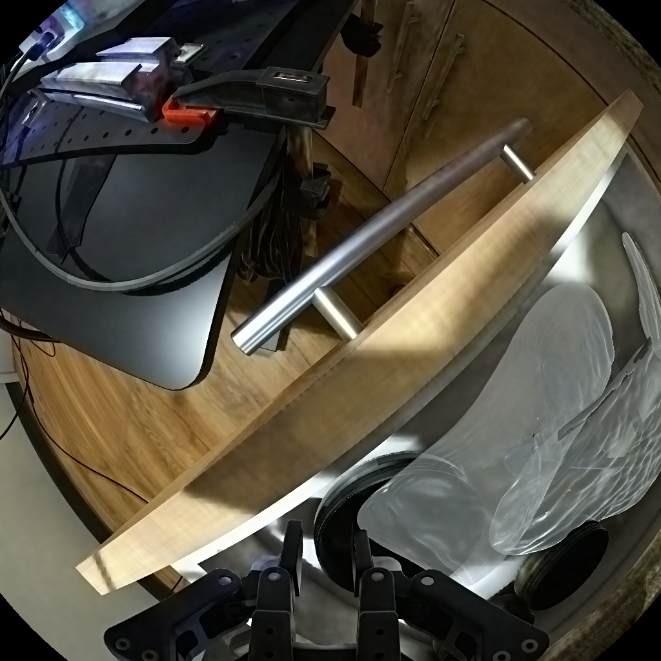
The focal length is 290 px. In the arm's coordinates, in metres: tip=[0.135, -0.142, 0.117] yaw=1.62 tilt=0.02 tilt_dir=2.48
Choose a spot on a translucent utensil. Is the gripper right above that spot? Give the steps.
Translucent utensil: at (652, 319)
Spot straight below the gripper: (326, 515)
Error right in the picture ≈ 0.292 m
Error up in the picture ≈ 0.116 m
Picture right, in the arm's axes = (cos(yaw), sin(yaw)) = (cos(1.62), sin(1.62)) = (-0.049, 0.999)
Picture up, in the arm's axes = (-sin(yaw), cos(yaw)) = (-0.999, -0.049)
Move = error right * picture right + error up * picture up = 0.292 * (-0.049, 0.999) + 0.116 * (-0.999, -0.049) = (-0.130, 0.286) m
Target = tip + move = (0.135, -0.142) + (-0.130, 0.286) = (0.005, 0.144) m
Length of the move = sqrt((-0.130)^2 + 0.286^2) = 0.314 m
Lined up (within 0.02 m)? 0.314 >= 0.02, so no
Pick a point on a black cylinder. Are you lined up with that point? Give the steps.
Black cylinder: at (553, 567)
Spot straight below the gripper: (326, 515)
Error right in the picture ≈ 0.202 m
Error up in the picture ≈ -0.106 m
Picture right, in the arm's axes = (cos(yaw), sin(yaw)) = (cos(1.62), sin(1.62)) = (-0.049, 0.999)
Picture up, in the arm's axes = (-sin(yaw), cos(yaw)) = (-0.999, -0.049)
Move = error right * picture right + error up * picture up = 0.202 * (-0.049, 0.999) + (-0.106) * (-0.999, -0.049) = (0.096, 0.207) m
Target = tip + move = (0.135, -0.142) + (0.096, 0.207) = (0.231, 0.065) m
Length of the move = sqrt(0.096^2 + 0.207^2) = 0.228 m
Lined up (within 0.02 m)? 0.228 >= 0.02, so no
